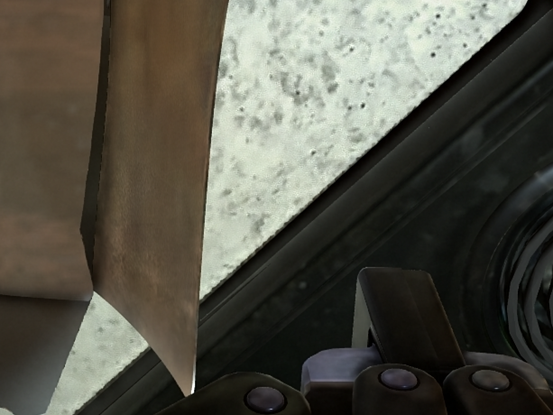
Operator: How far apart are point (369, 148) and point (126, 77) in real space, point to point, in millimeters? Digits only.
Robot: 323
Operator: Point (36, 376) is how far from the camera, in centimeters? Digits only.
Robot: 23.4
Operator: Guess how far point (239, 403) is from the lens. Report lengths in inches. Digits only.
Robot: 4.6
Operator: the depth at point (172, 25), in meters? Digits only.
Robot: 0.197
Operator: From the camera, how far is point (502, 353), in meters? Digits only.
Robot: 0.549
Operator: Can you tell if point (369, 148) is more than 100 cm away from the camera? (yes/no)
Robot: No
